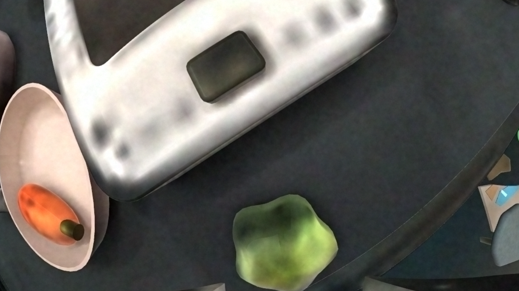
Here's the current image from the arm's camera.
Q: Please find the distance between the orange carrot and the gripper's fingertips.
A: around 148 mm
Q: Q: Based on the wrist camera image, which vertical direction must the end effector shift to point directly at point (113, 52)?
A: up
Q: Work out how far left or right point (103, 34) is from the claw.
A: 87 mm left
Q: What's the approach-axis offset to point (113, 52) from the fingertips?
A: around 5 mm
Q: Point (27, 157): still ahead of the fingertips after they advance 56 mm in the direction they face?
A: no
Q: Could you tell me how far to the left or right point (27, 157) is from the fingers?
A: 210 mm left
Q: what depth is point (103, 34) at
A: around 86 mm
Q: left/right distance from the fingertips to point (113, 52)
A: 79 mm left
